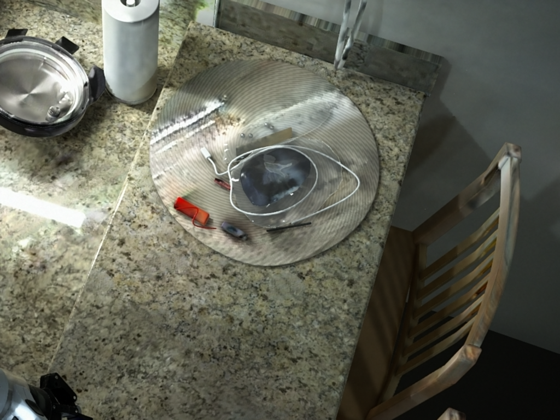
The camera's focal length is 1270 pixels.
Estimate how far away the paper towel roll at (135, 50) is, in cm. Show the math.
Real size: about 10.6 cm
Opposite edges: (103, 50), (158, 50)
Apparent size = 158 - 103 = 55 px
Depth = focal length * real size / apparent size = 1270 * 10.6 / 55 = 244.8 cm
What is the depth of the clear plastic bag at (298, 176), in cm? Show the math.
Real size: about 21.8 cm
Opposite edges: (236, 201), (340, 160)
Apparent size = sqrt((340 - 236)^2 + (201 - 160)^2) = 112 px
Depth = focal length * real size / apparent size = 1270 * 21.8 / 112 = 247.2 cm
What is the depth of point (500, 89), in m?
2.51
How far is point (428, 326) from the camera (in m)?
2.57
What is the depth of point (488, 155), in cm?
271.4
